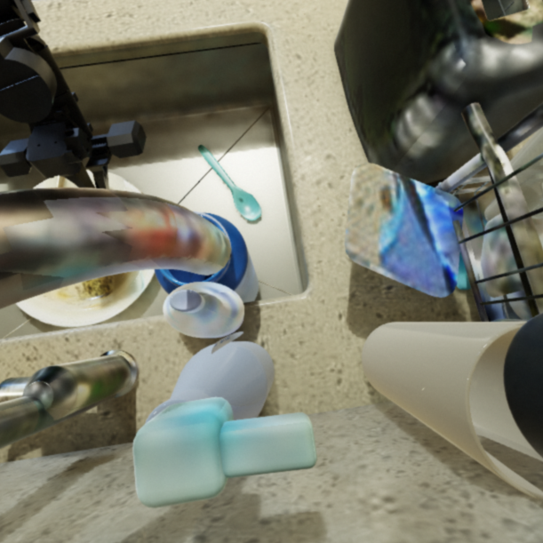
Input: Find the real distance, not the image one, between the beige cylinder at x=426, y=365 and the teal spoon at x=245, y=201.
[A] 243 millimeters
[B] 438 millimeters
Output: [B]
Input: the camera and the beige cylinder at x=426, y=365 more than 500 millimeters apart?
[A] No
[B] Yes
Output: [A]
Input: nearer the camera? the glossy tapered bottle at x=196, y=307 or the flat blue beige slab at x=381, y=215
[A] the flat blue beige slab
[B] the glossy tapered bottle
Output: [B]
